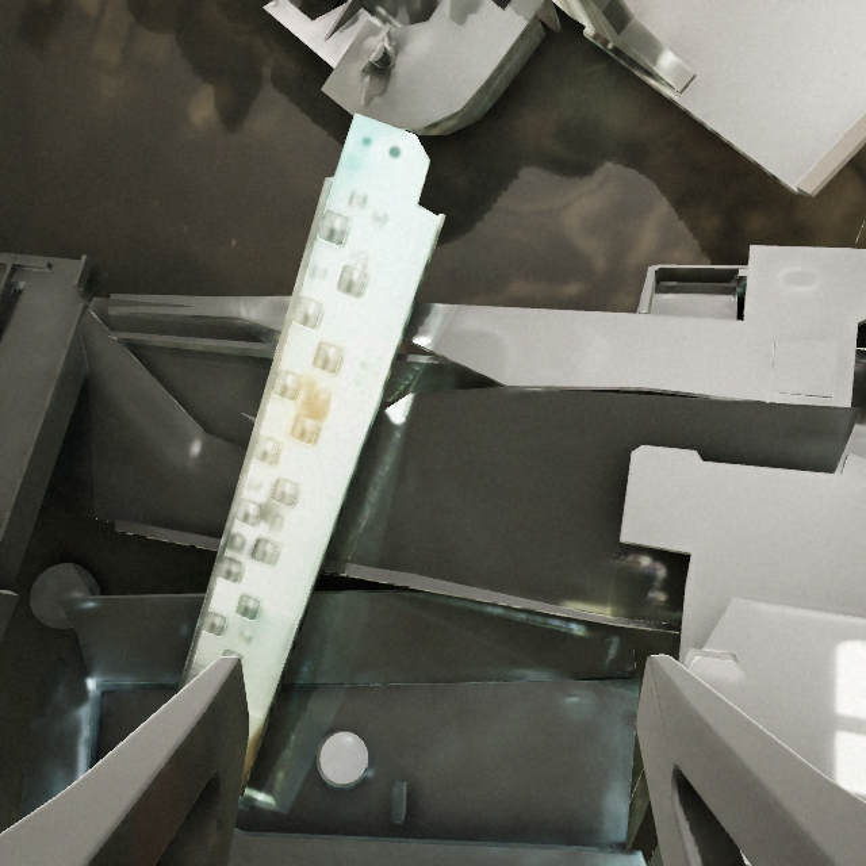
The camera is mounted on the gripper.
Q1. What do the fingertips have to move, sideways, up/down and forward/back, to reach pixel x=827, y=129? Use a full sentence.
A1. The end effector reaches pixel x=827, y=129 with its fingertips after moving 4.8 inches right, 2.5 inches up and 6.5 inches forward.

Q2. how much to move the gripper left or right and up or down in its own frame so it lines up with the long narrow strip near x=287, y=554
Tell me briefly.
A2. The gripper should go 2.0 inches left and 2.9 inches down.

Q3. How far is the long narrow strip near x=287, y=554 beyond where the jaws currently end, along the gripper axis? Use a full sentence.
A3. Counting only the direction the gripper points, the long narrow strip near x=287, y=554 is ahead of the jaw tips by 5.3 inches.

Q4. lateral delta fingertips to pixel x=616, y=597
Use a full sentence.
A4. The lateral move that lines the hand up with pixel x=616, y=597 is 2.3 inches right.

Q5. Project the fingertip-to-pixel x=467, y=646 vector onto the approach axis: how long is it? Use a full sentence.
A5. In the gripper's forward direction, the gap from the tips to pixel x=467, y=646 measures 5.6 inches.

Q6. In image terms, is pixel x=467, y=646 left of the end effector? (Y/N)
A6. N

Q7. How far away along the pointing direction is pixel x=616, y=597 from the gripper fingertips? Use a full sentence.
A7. The fingertips would draw level with pixel x=616, y=597 after a forward move of 4.4 inches.

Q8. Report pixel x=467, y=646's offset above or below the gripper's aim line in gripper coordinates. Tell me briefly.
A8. Move the gripper 4.8 inches down.

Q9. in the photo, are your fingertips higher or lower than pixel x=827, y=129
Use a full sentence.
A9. The fingertips are lower in the photo.

